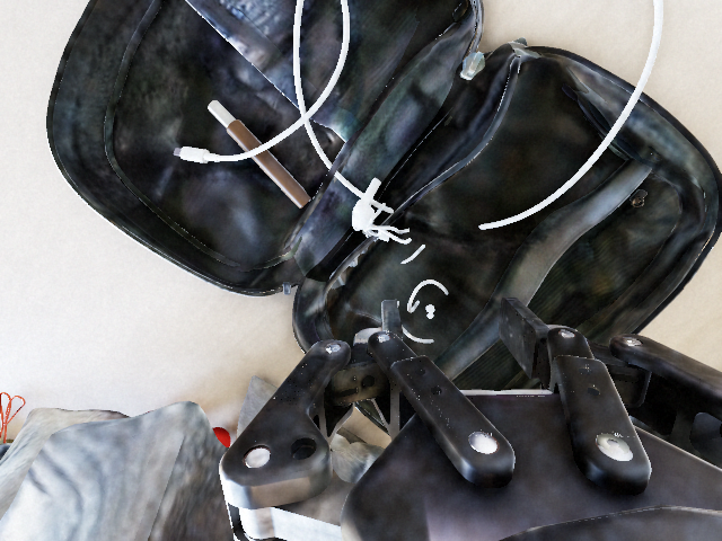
### Find the distance between the white tangled strands at pixel (368, 215) and the camera. A rough figure will do.
19 centimetres.

### Camera-to-pixel (120, 12) range? A rough figure will do.
18 centimetres.

### How far is the white charging cable at pixel (201, 156) from where the picture was taken? A rough figure will do.
19 centimetres or so.

### What's the z-distance of pixel (480, 374) from the camera? A rough figure will do.
That's 22 centimetres.

### What is the distance between the slim brown stick at pixel (298, 196) and the white tangled strands at pixel (368, 215), measured point to point? A rough figure will do.
It comes to 4 centimetres.

